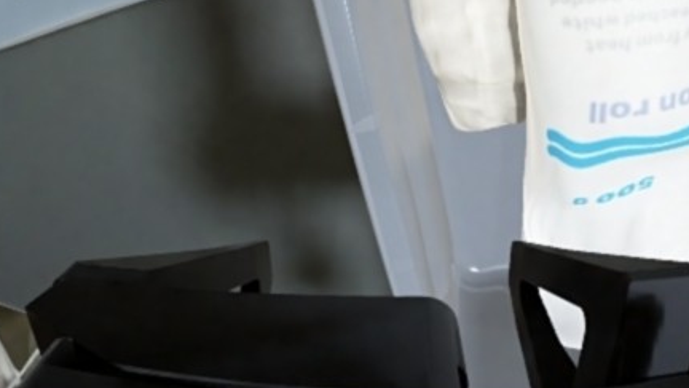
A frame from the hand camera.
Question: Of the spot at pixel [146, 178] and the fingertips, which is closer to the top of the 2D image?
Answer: The spot at pixel [146, 178]

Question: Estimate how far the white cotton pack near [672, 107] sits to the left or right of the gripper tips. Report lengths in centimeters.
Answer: 13.5 centimeters to the right

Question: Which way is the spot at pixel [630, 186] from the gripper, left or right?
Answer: Right

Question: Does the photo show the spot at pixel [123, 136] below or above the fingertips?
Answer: Above

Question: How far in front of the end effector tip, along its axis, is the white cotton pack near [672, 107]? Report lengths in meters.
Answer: 0.086 meters

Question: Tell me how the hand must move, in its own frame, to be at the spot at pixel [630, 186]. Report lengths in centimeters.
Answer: 12.5 centimeters to the right, then 1.4 centimeters down, then 10.3 centimeters forward

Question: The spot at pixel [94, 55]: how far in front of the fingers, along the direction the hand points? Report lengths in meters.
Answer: 0.209 meters

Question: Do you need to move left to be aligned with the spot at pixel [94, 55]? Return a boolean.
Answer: True

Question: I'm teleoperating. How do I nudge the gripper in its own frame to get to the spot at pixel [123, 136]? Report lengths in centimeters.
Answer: 20.8 centimeters to the left, then 1.7 centimeters down, then 21.7 centimeters forward

